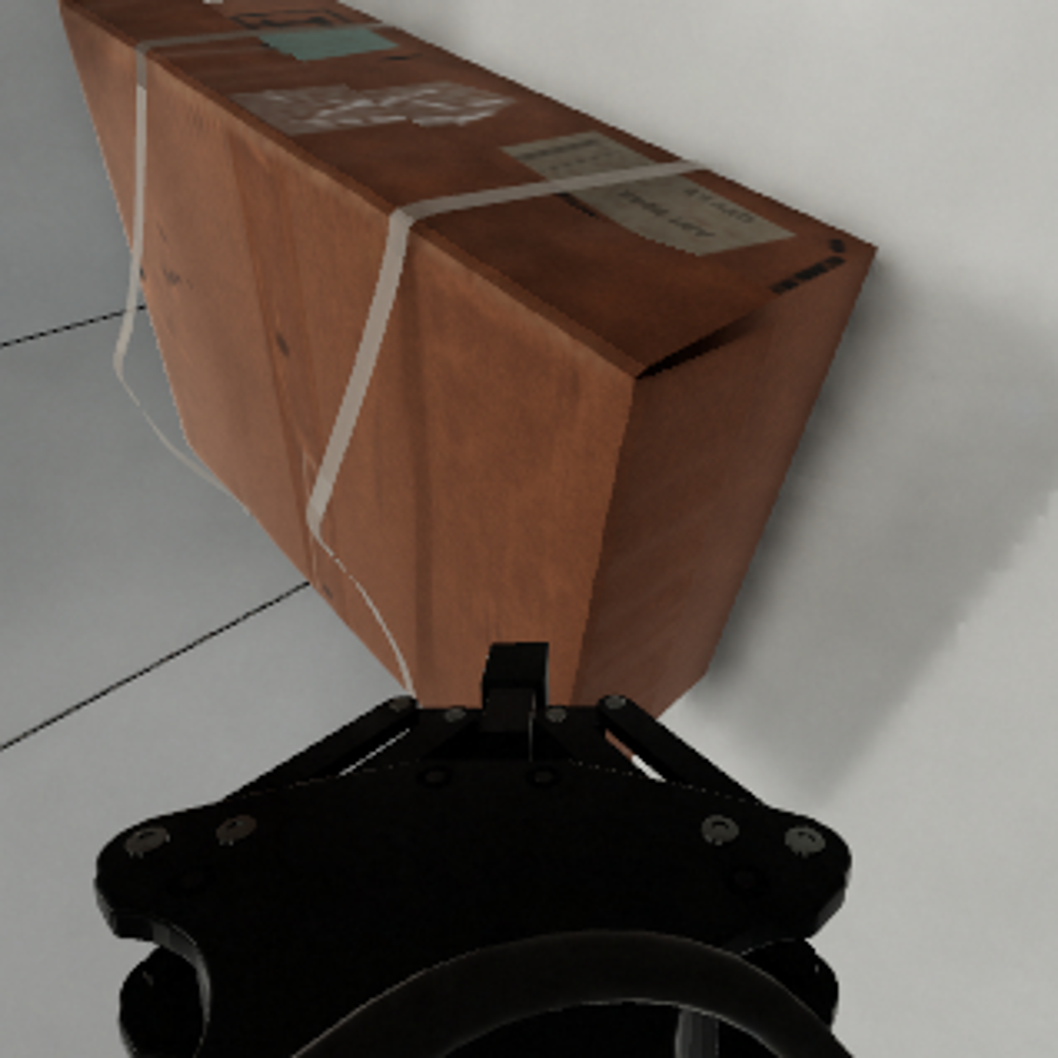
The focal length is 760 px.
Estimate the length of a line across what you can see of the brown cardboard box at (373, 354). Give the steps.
Real size ≈ 30.1 cm
Edge pixels: (283, 555), (499, 76)
Size in the image = √((499 - 283)² + (555 - 76)²) = 525 px
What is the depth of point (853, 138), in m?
0.274
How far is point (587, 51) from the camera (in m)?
0.341
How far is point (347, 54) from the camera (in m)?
0.376
